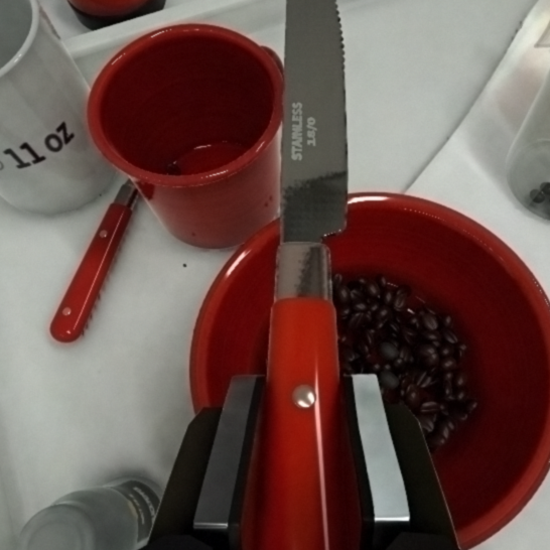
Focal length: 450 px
Say the depth of the spot at pixel (x=112, y=177).
(A) 142 millimeters
(B) 300 millimeters

(B) 300 millimeters

Let me know how far beyond the spot at pixel (x=518, y=396) the spot at pixel (x=355, y=316) sits along the viewing direction.
(A) 18 millimeters
(B) 80 millimeters
(C) 37 millimeters
(D) 8 millimeters

(C) 37 millimeters

Does the spot at pixel (x=38, y=167) or the spot at pixel (x=296, y=291) sit farther from the camera?
(A) the spot at pixel (x=38, y=167)
(B) the spot at pixel (x=296, y=291)

(A) the spot at pixel (x=38, y=167)

